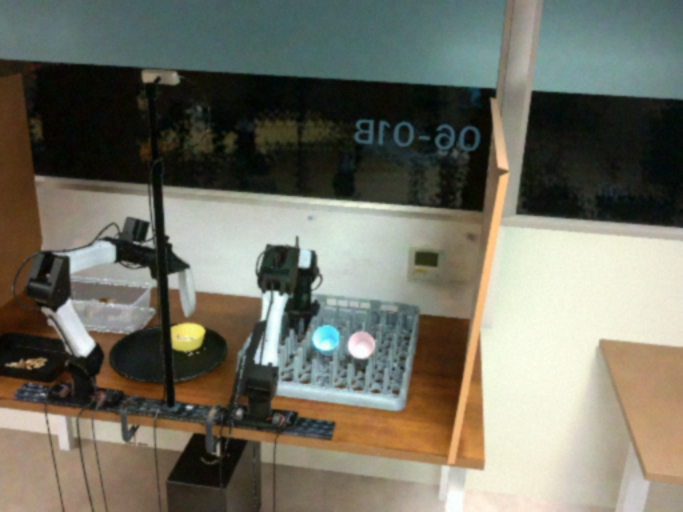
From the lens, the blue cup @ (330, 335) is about 221 centimeters away.
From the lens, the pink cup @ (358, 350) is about 220 centimeters away.
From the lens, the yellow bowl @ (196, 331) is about 241 centimeters away.
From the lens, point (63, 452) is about 302 centimeters away.
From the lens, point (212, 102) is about 253 centimeters away.
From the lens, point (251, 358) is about 192 centimeters away.
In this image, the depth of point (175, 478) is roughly 226 centimeters.
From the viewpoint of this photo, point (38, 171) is 273 centimeters away.
